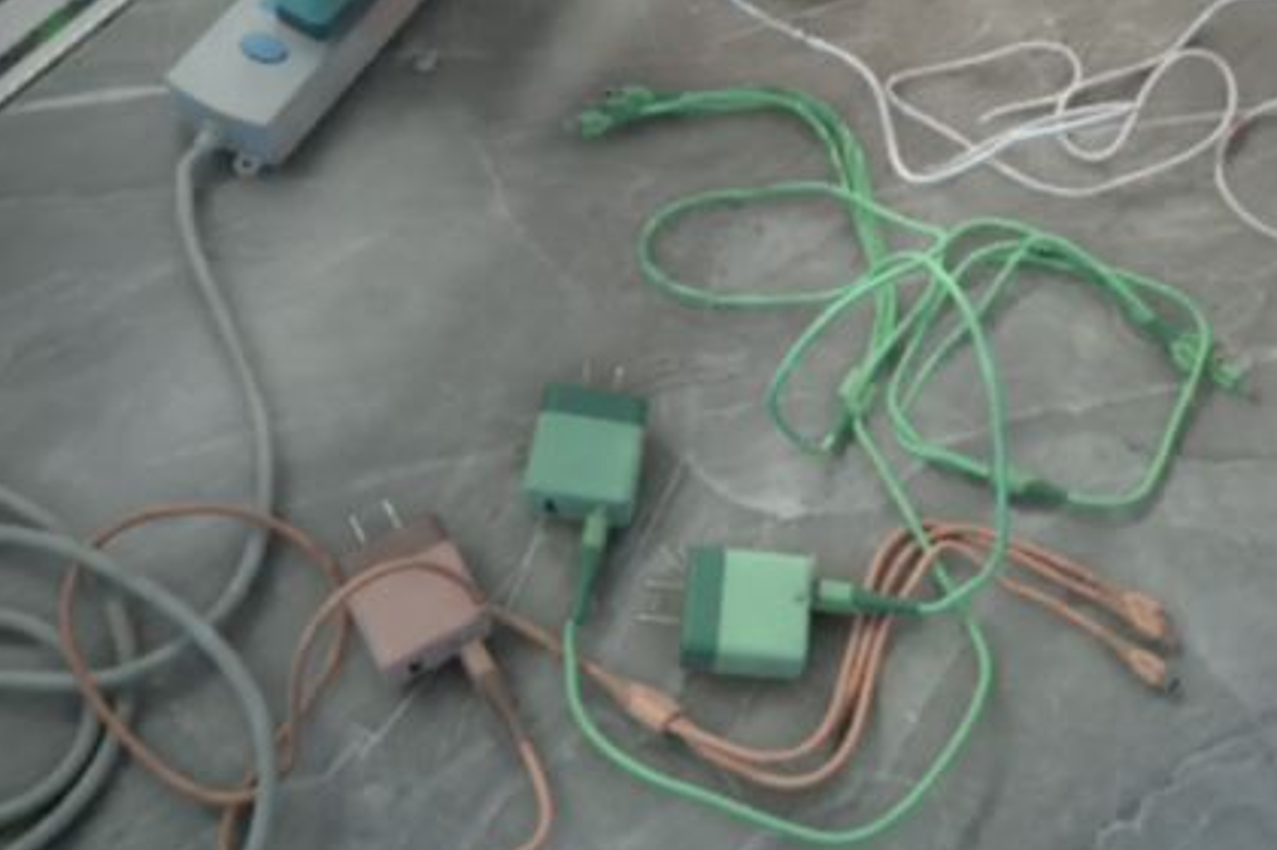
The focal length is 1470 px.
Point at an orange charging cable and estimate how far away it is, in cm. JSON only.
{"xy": [626, 696], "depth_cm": 51.7}
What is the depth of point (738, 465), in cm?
58.3
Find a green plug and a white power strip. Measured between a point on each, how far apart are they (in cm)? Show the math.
Green plug: pixel (583, 426), depth ≈ 55.3 cm
White power strip: pixel (232, 95), depth ≈ 60.2 cm
Difference across the image ≈ 20.0 cm
Depth difference = 60.2 − 55.3 = 4.9 cm
Straight-line distance = √(difference across the image² + depth difference²) = √(20.0² + 4.9²) = 20.6 cm
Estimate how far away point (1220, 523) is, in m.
0.60
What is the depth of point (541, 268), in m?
0.62
